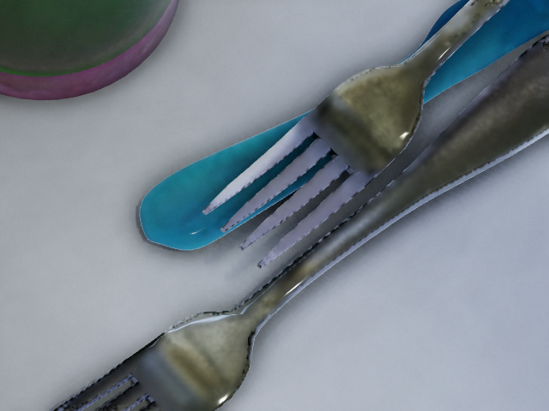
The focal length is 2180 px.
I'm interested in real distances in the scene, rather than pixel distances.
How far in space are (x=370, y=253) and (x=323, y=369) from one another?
0.116ft

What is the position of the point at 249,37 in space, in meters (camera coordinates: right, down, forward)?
(-0.007, -0.047, 0.614)

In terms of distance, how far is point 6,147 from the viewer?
23.56 inches

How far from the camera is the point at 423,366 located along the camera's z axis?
23.05 inches

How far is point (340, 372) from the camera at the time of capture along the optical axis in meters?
0.583

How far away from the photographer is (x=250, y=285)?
590 millimetres

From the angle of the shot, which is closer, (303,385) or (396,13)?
(303,385)

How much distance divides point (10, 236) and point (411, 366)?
0.373ft

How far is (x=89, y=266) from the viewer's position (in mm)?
589

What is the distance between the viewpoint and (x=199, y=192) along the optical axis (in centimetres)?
58.9

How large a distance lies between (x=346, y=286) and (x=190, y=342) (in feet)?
0.150

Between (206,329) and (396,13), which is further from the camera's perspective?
(396,13)

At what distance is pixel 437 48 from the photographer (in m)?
0.596

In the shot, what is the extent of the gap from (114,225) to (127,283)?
0.017 m

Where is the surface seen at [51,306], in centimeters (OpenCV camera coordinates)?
(-6.0, 2.7, 58.4)

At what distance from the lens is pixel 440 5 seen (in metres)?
0.621

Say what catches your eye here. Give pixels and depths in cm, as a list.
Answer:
- fork [377, 120]: 59.8 cm
